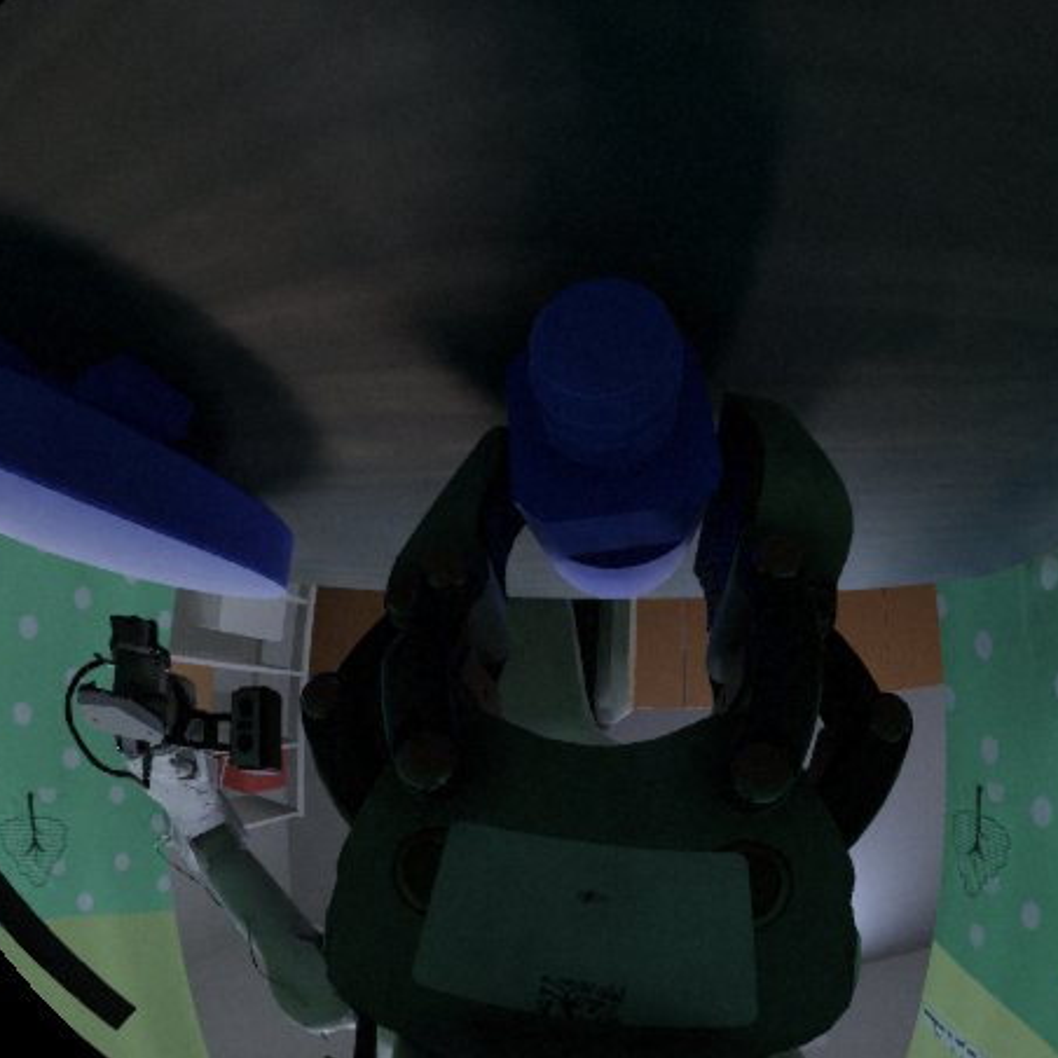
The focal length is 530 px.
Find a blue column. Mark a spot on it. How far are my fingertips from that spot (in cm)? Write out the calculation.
Where the fingertips would meet: at (615, 433), depth ≈ 13.0 cm
Blue column: at (593, 485), depth ≈ 8.5 cm
Ahead = object depth - fingertip depth = 8.5 - 13.0 = -4.5 cm
Right of the fingertips ≈ -0.5 cm
Down from the fingertips ≈ 1.2 cm
Straight-line distance = √(ahead² + right² + down²) = √((-4.5)² + (-0.5)² + 1.2²) = 4.7 cm
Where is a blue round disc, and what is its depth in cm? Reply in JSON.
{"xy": [104, 495], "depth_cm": 6.9}
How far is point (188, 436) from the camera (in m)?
0.147
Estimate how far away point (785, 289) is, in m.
0.088
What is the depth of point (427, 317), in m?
0.098
